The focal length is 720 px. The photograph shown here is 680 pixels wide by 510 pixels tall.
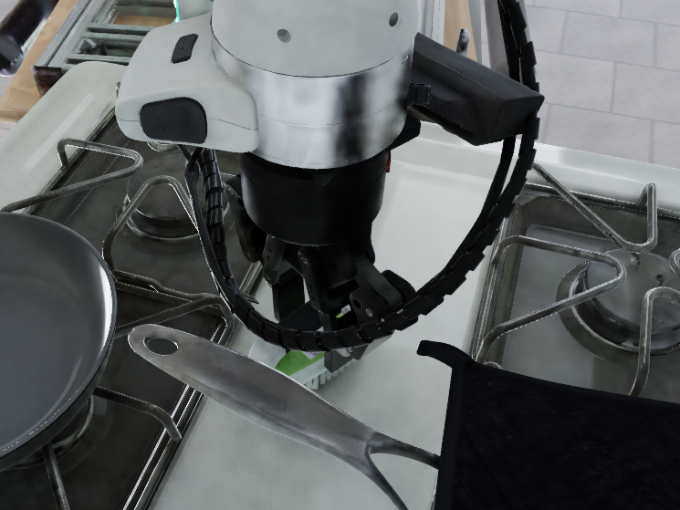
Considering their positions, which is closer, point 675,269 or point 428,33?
point 675,269

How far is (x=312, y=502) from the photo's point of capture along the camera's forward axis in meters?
0.438

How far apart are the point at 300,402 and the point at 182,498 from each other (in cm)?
16.0

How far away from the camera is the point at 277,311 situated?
18.72 inches

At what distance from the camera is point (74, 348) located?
46.4 cm

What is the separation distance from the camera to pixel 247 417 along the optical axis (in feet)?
1.045

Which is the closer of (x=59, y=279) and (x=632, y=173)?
(x=59, y=279)

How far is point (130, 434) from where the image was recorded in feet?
1.599

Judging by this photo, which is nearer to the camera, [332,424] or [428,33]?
[332,424]

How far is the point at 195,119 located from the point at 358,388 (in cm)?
25.3

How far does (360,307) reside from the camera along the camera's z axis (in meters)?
0.374

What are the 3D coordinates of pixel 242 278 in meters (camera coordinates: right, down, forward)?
(-0.082, 0.020, 0.593)

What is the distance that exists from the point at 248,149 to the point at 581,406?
0.196 meters

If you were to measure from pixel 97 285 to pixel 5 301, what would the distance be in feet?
0.252

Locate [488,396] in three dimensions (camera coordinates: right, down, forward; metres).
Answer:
(0.068, 0.065, 0.329)

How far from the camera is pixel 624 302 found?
550 mm

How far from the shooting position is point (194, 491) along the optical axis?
44.0 cm
